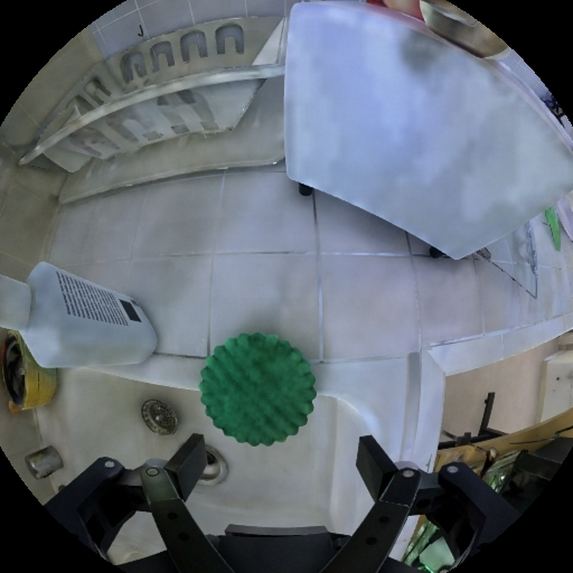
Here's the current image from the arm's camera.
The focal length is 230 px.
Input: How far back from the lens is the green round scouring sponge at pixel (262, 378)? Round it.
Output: 16 cm.
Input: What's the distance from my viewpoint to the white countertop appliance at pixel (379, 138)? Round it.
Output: It's 13 cm away.
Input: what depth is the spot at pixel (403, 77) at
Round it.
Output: Approximately 8 cm.
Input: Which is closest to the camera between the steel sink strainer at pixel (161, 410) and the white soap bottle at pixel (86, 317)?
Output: That's the white soap bottle.
